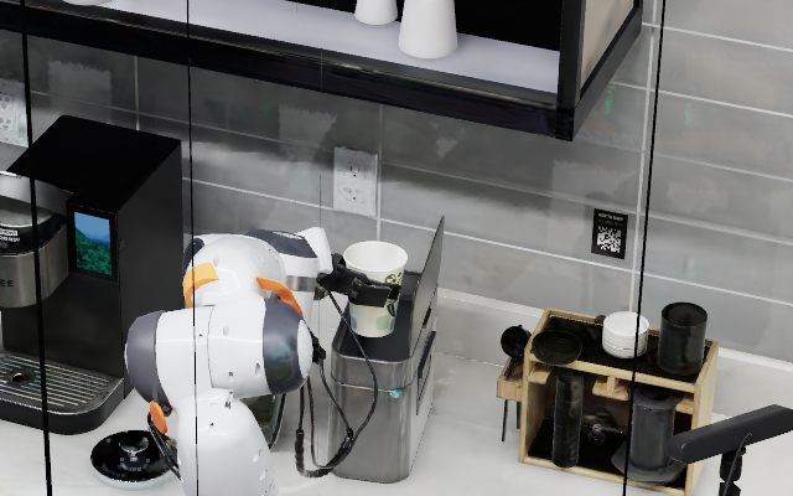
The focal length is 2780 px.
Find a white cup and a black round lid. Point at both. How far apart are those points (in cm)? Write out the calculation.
White cup: pixel (439, 22), depth ≈ 369.9 cm
Black round lid: pixel (563, 349), depth ≈ 394.4 cm
Gap across the image ≈ 47.7 cm
Depth gap = 394.4 − 369.9 = 24.5 cm
Total distance = √(gap across the image² + depth gap²) = √(47.7² + 24.5²) = 53.6 cm
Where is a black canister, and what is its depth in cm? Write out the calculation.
Position in the image: (677, 318)
Edge pixels: (679, 375), (685, 302)
Size in the image = √((685 − 679)² + (375 − 302)²) = 73 px
Actual size ≈ 10.3 cm
Distance = focal length × actual size / size in the image = 2780 × 10.3 / 73 = 392.2 cm
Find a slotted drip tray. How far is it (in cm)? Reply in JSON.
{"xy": [82, 397], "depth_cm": 409.1}
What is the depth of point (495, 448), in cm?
407.5
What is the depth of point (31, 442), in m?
4.06
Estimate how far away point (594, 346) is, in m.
3.96
